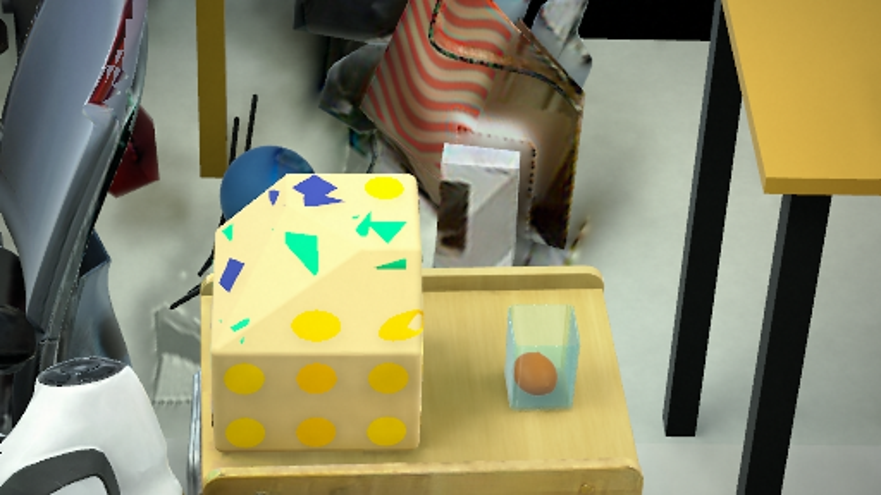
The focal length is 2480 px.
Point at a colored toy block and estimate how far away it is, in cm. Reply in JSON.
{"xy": [291, 384], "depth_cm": 212.3}
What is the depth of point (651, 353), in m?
3.869
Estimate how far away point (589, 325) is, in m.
2.333
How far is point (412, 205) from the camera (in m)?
2.171
